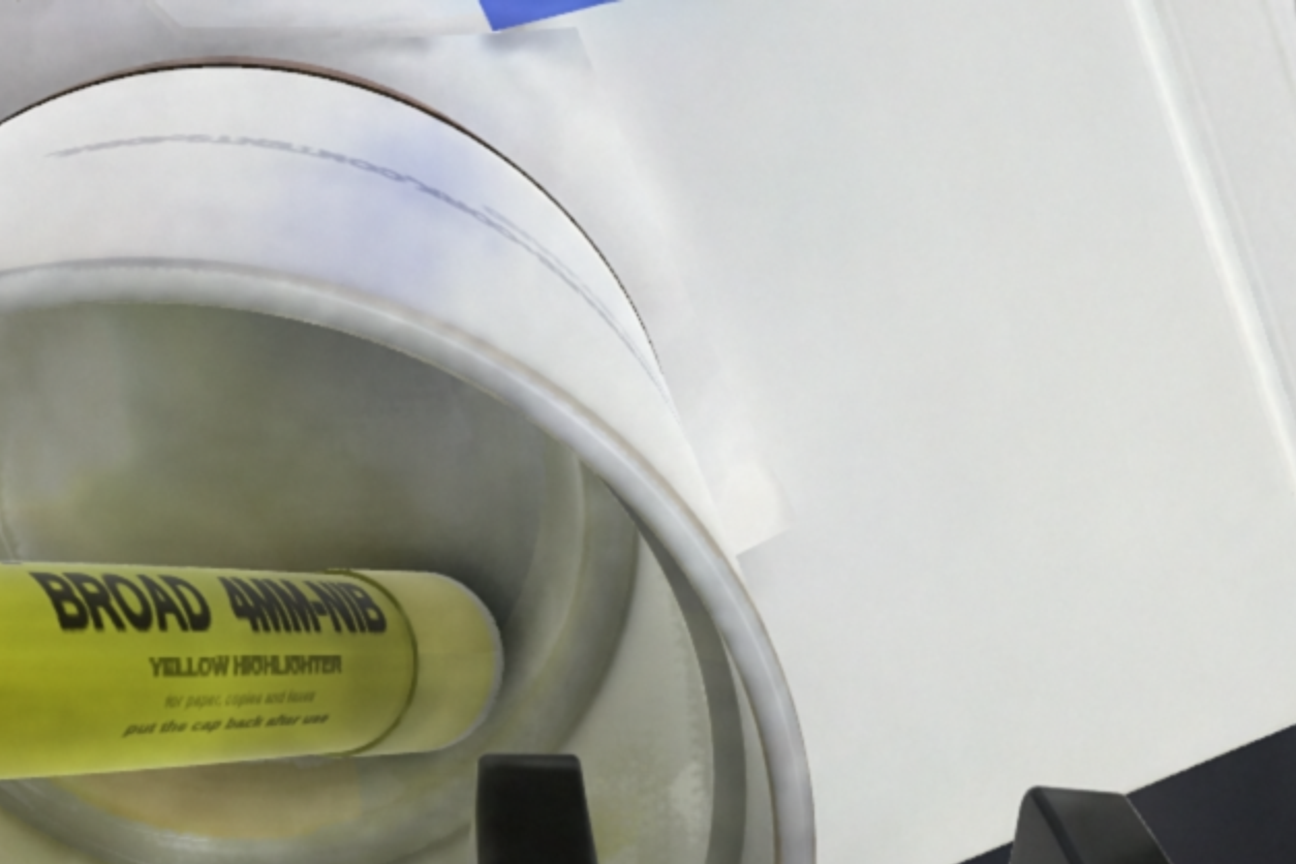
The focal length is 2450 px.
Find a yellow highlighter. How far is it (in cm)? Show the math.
Location: (162, 693)
Edges: (193, 566), (193, 764)
Apparent span = 764 - 566 = 198 px
Real span ≈ 1.7 cm
Distance from the camera = focal length * real span / apparent span = 2450 * 1.7 / 198 = 21.0 cm
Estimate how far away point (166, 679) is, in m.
0.192
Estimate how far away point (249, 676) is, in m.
0.204
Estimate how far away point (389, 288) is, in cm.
15.6
